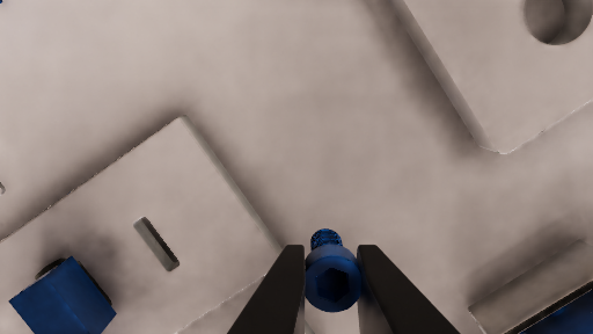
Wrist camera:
<question>The small blue cylinder seen at (332, 295) — depth? Answer in a sentence.</question>
<answer>The small blue cylinder seen at (332, 295) lies at roughly 4.2 inches from the camera.</answer>
<question>If you measured from the camera, would the blue block seen at (58, 306) or point (418, 226) be closer? Answer in a sentence.</question>
<answer>Between the blue block seen at (58, 306) and point (418, 226), the one that comes first in depth is the blue block seen at (58, 306).</answer>
<question>distance from camera to point (99, 175)? Tell me briefly.</question>
<answer>Measured from the camera, point (99, 175) is 5.4 inches away.</answer>
<question>Using depth, how far is point (418, 226) from the blue block seen at (58, 306)? Answer in a sentence.</question>
<answer>From point (418, 226) to the blue block seen at (58, 306) it is 4.0 inches.</answer>
<question>Depth of point (568, 239) from the viewer? Tell me briefly.</question>
<answer>Along the camera's viewing axis, point (568, 239) is 5.8 inches out.</answer>
<question>At what distance from the camera does point (343, 213) appear? Tell me briefly.</question>
<answer>The camera depth at point (343, 213) is 5.8 inches.</answer>
<question>How far is point (140, 36) from me, looking through this camera? Use a full sentence.</question>
<answer>The distance from the camera to point (140, 36) comes out to 5.5 inches.</answer>
